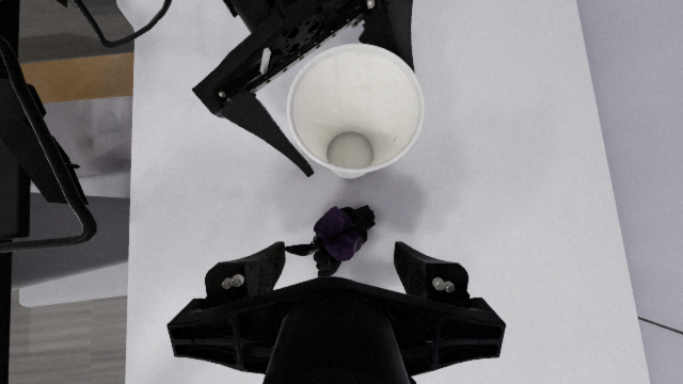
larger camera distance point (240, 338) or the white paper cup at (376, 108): the white paper cup at (376, 108)
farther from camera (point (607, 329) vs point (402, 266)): point (607, 329)
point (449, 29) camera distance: 26.0 cm
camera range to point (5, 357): 24.2 cm
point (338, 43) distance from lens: 25.9 cm
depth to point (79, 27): 107.5 cm
